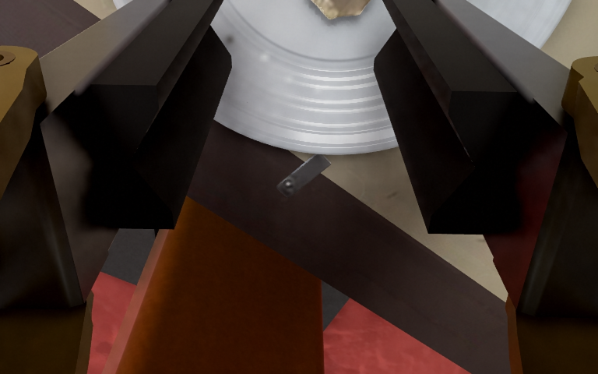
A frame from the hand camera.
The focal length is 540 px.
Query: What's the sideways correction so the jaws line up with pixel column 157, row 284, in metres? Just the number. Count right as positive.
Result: -0.114
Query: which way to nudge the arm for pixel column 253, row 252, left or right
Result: left
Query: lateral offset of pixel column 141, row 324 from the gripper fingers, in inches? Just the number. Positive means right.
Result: -4.6
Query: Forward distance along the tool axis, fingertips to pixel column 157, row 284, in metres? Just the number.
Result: 0.201
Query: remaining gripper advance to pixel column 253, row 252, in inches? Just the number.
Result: 11.0
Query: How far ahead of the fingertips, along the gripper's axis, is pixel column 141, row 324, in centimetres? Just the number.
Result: 15.8
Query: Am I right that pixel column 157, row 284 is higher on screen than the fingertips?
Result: no
